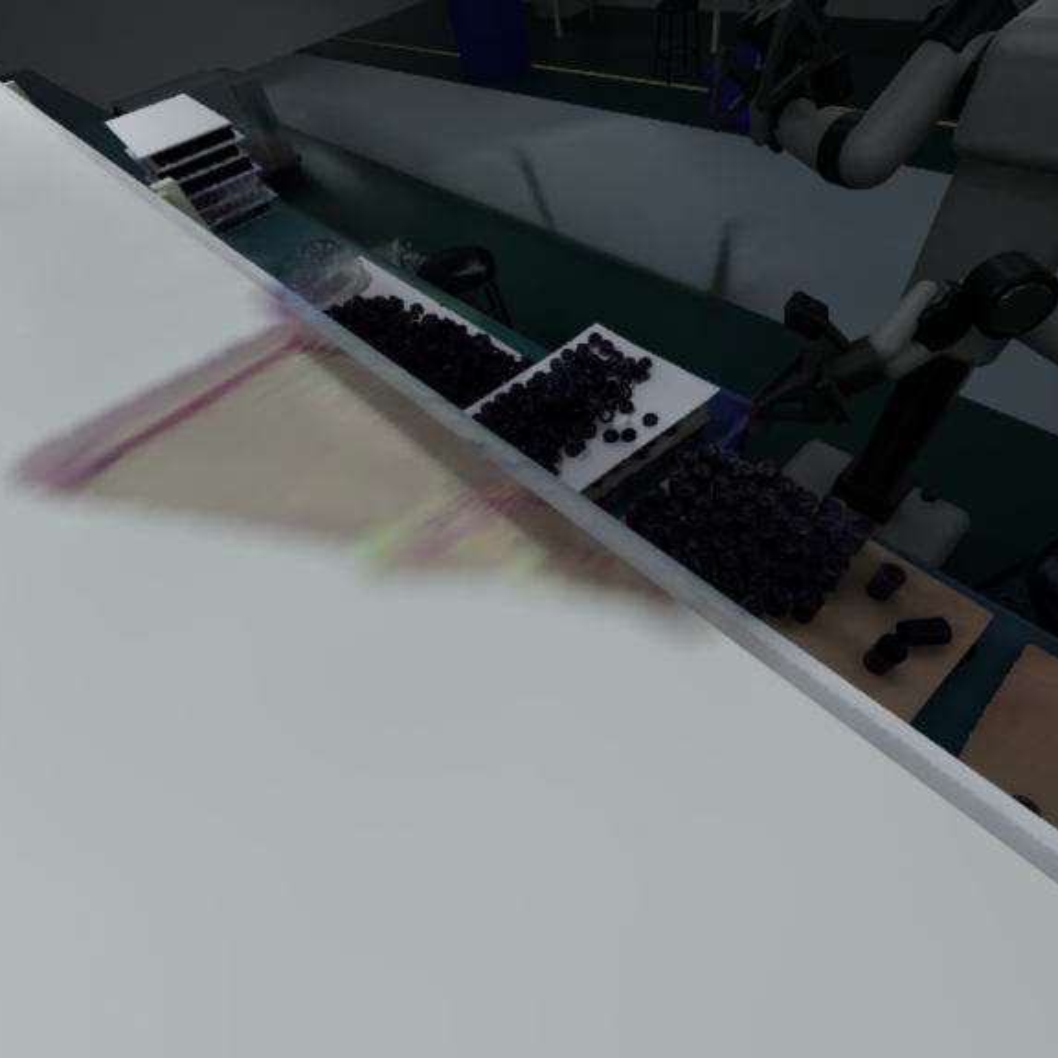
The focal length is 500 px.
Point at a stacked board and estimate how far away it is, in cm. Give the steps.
Position in the image: (169, 136)
Endpoints: (121, 141), (209, 108)
Apparent size = √((209 - 121)² + (141 - 108)²) = 94 px
Physical size ≈ 28.0 cm
Depth = focal length · physical size / apparent size = 500 · 28.0 / 94 = 148.9 cm
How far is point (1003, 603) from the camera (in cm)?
135.8
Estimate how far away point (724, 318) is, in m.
2.202
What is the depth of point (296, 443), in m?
0.460
